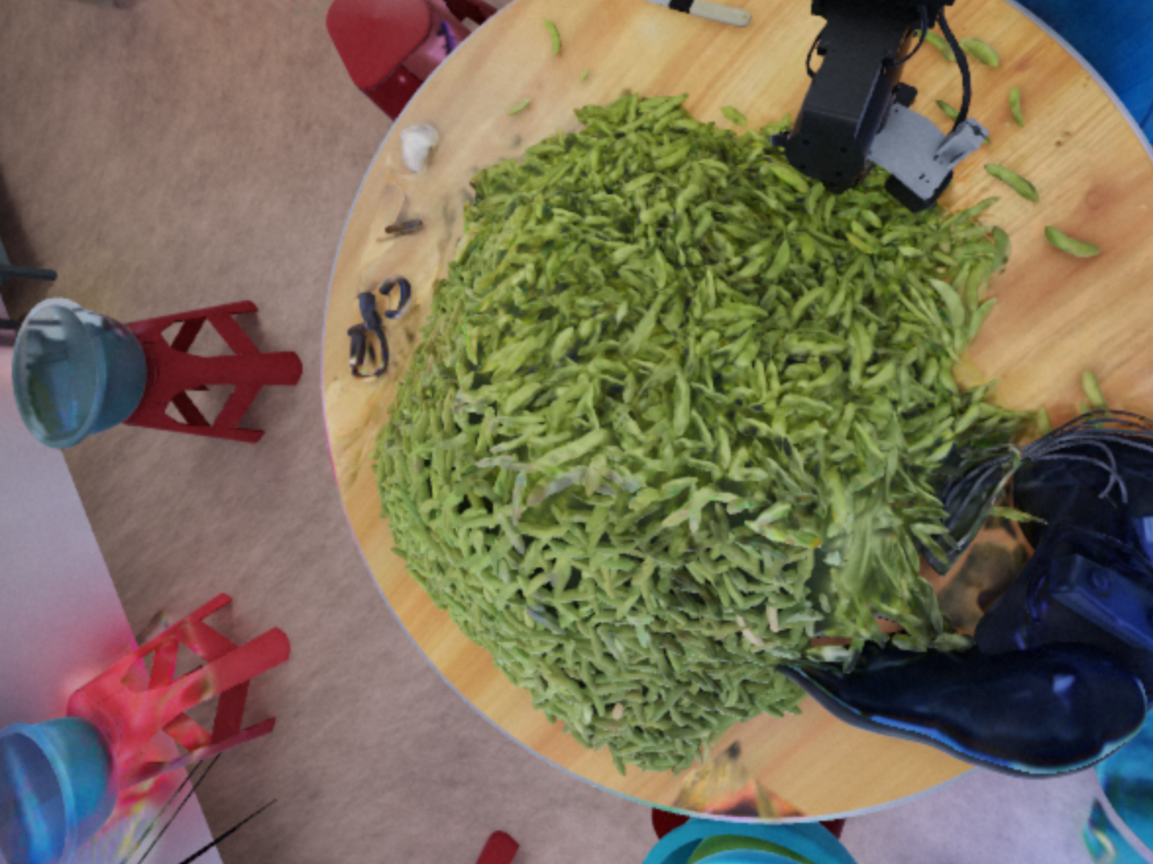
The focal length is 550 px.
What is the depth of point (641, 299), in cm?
53.3
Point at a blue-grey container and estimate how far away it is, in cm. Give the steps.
Location: (99, 401)
Edges: (41, 302), (104, 429)
Size in the image = sqrt((104 - 41)**2 + (429 - 302)**2) = 142 px
Physical size ~ 40.1 cm
Distance from the camera = focal length * physical size / size in the image = 550 * 40.1 / 142 = 155.3 cm
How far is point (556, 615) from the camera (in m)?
0.603
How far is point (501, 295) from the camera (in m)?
0.600
